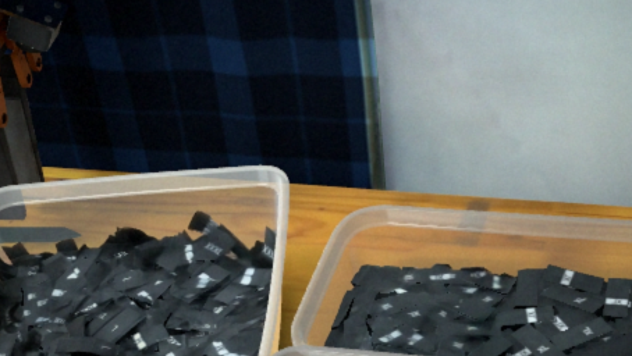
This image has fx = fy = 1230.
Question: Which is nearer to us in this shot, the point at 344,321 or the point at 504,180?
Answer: point at 344,321

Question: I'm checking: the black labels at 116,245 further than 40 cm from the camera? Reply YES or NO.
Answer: YES

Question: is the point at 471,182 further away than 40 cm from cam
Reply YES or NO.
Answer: YES

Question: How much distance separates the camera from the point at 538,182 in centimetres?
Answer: 71.5

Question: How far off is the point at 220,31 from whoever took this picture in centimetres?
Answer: 71.3

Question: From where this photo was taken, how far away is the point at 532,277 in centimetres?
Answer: 63.1

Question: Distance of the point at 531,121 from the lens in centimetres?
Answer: 69.3

